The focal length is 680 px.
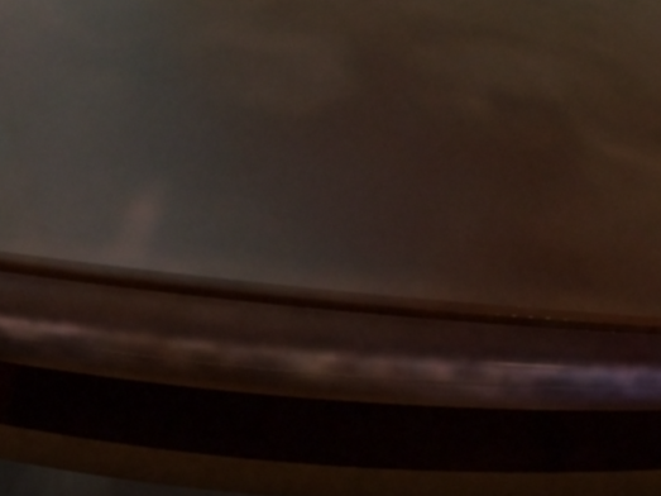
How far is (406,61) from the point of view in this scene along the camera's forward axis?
4.92 inches

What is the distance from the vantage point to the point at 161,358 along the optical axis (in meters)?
0.089

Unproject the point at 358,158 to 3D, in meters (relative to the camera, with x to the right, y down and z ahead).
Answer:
(0.004, -0.014, 0.107)

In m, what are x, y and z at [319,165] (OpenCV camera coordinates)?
(-0.002, -0.013, 0.104)

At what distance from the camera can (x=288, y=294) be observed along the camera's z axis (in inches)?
3.51

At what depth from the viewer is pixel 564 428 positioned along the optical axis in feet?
0.630

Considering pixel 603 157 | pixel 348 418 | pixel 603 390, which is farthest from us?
pixel 348 418

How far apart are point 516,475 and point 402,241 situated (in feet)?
0.166

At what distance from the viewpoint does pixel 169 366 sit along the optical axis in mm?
90

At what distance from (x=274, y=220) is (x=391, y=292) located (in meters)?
0.019

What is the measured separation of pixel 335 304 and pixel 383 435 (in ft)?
0.363

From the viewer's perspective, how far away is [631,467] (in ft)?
0.505

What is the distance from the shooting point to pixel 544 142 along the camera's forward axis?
0.118 m

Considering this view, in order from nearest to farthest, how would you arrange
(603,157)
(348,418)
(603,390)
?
(603,390), (603,157), (348,418)

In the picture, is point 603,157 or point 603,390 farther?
point 603,157

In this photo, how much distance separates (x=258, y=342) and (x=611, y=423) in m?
0.119

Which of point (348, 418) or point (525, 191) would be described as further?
point (348, 418)

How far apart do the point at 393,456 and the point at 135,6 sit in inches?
5.30

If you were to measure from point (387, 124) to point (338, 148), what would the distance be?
11mm

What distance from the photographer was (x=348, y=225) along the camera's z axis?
0.098 m

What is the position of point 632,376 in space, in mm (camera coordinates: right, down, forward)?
(46, 20, 97)

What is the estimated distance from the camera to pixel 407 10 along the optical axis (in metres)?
0.137

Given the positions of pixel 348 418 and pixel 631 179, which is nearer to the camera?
pixel 631 179
